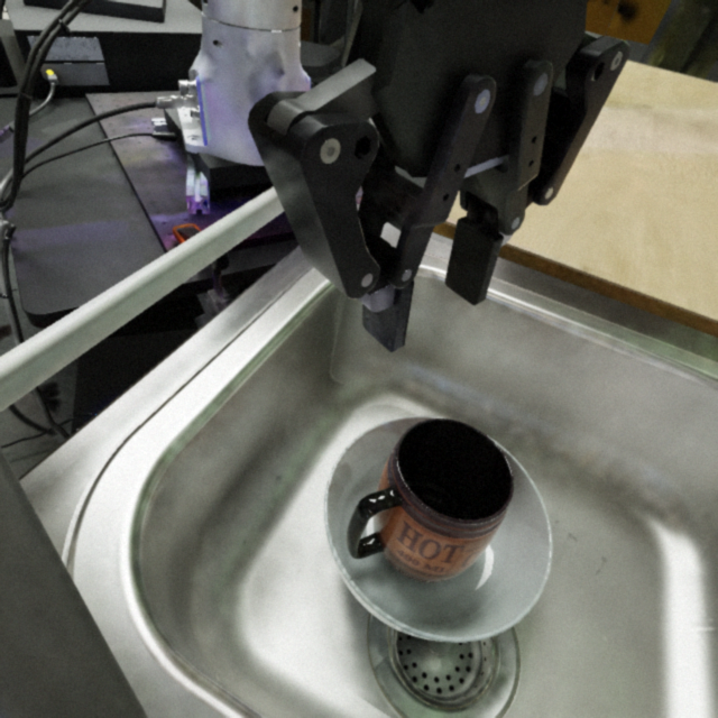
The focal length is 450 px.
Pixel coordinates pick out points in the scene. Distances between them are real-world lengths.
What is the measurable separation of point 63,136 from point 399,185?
608 millimetres

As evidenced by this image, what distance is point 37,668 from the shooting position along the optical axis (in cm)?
10.9

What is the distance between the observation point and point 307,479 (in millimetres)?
420

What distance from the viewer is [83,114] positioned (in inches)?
29.27

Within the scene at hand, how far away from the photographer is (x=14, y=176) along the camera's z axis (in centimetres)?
43.1

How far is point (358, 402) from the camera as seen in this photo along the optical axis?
0.489 metres

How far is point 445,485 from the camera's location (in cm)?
40.9

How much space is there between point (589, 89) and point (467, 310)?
27.5cm

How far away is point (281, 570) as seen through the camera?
0.364 m

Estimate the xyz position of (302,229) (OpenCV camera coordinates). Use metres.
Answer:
(-0.017, -0.040, 0.139)

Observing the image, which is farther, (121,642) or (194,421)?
(194,421)

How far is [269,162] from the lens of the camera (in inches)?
4.83

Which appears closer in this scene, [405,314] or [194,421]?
[405,314]

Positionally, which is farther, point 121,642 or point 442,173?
point 121,642

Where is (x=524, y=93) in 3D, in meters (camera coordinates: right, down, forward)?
(0.049, -0.078, 0.134)

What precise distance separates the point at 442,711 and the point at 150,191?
62.6 cm

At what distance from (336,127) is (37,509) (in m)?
0.240
